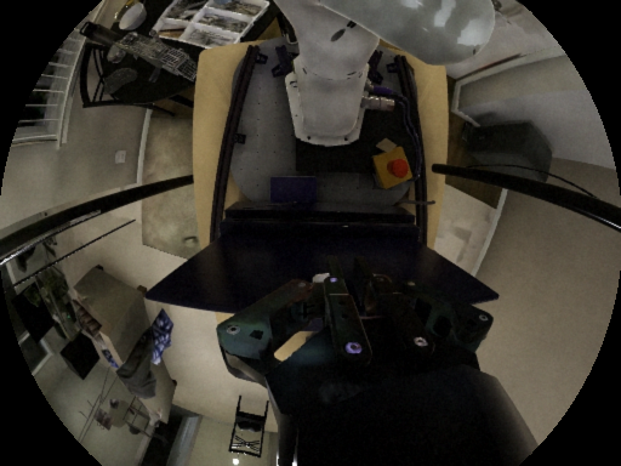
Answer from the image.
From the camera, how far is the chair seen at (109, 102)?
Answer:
61.6 cm.
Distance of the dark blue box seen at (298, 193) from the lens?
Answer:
47.4 cm.
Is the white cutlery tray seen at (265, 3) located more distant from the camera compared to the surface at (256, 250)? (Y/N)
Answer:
Y.
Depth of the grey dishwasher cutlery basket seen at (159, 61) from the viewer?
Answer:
44.9 cm.
